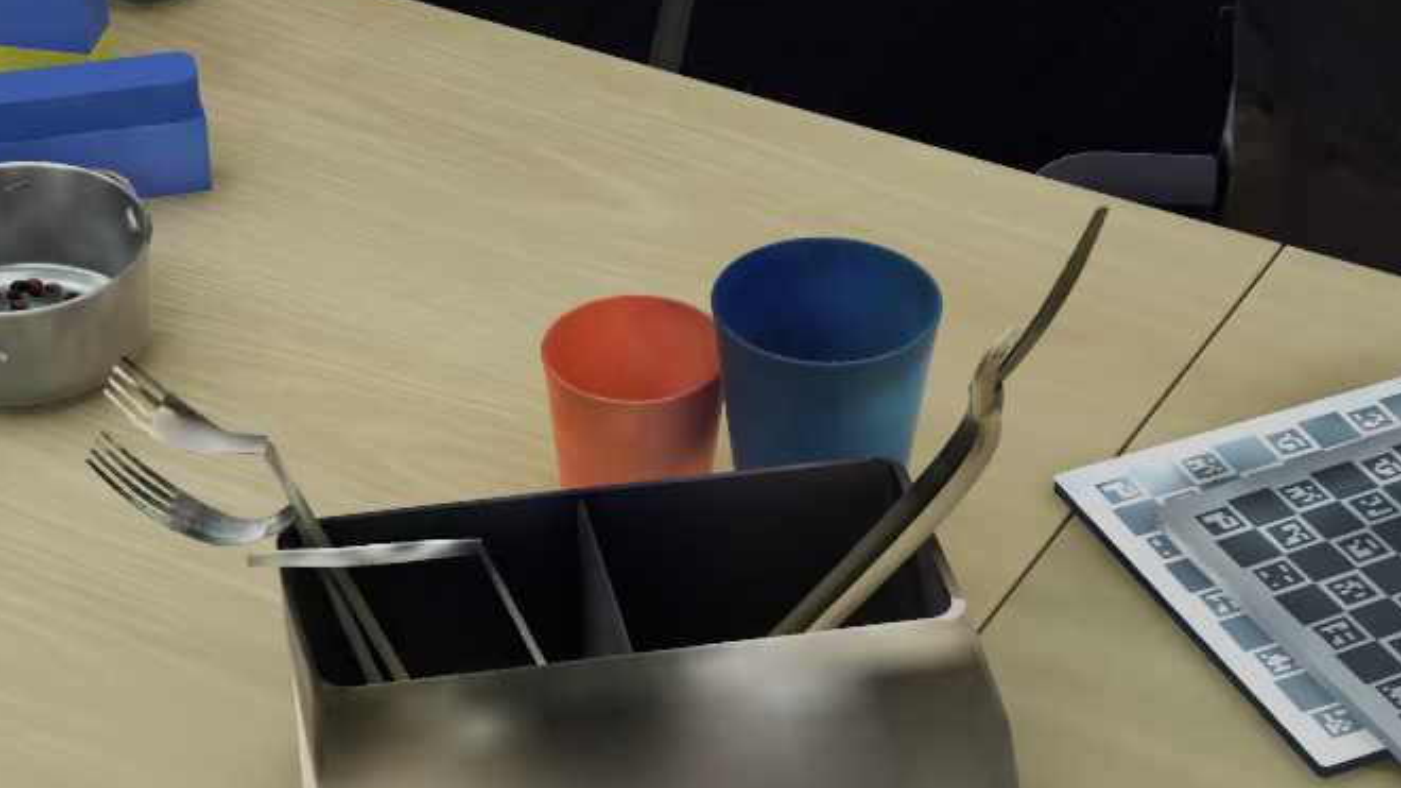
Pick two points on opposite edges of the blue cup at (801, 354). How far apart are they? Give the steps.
Real size ≈ 8.1 cm
Edge pixels: (717, 354), (931, 354)
Size in pixels = 931 − 717 = 214 px
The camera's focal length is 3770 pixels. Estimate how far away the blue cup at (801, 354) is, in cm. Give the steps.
Depth = focal length × real size / size in pixels = 3770 × 8.1 / 214 = 142.7 cm
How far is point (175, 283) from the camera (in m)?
1.672
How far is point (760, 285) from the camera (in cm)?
146.7
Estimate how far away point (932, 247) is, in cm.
168.8
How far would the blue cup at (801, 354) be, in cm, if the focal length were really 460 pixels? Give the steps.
Depth = focal length × real size / size in pixels = 460 × 8.1 / 214 = 17.4 cm
